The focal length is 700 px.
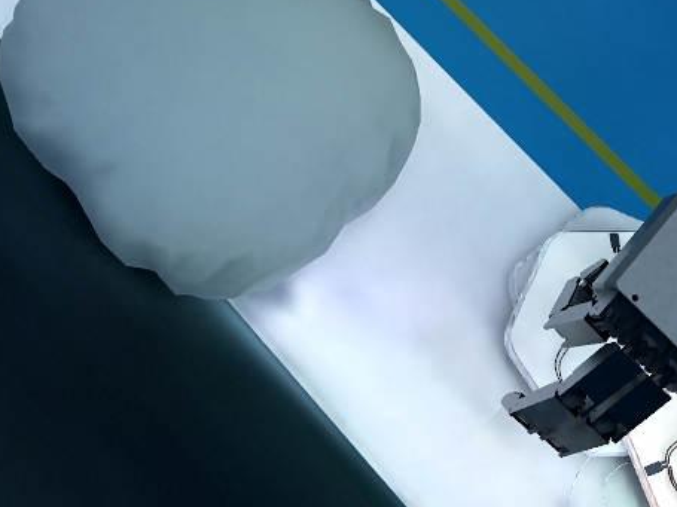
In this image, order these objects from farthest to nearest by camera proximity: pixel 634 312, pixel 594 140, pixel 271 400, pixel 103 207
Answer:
pixel 594 140, pixel 271 400, pixel 103 207, pixel 634 312

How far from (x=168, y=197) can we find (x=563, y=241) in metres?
0.388

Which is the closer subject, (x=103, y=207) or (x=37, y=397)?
(x=103, y=207)

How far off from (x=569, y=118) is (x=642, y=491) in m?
1.091

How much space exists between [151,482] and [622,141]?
53.04 inches

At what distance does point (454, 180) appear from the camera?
0.724 metres

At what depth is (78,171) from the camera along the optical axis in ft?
1.853

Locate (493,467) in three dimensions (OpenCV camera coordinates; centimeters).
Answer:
(14.4, 19.9, 65.3)

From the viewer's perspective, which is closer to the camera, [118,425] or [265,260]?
[265,260]

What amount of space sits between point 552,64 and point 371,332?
117.5 cm

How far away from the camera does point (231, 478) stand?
24.57 inches

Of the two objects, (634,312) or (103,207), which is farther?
(103,207)

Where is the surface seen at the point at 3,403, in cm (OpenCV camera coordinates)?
(-29.8, 13.4, 61.6)

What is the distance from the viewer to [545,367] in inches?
25.89

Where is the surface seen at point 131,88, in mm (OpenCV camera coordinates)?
(-162, -129, 541)

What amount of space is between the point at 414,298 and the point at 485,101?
100.2cm

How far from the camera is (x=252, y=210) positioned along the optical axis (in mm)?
546

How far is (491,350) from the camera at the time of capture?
0.682m

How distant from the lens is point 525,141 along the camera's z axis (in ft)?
5.118

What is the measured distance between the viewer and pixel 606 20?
1.671 meters

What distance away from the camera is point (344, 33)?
582 millimetres

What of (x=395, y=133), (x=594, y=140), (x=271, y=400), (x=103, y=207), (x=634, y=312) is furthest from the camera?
(x=594, y=140)

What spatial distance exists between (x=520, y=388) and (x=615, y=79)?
119.2 cm
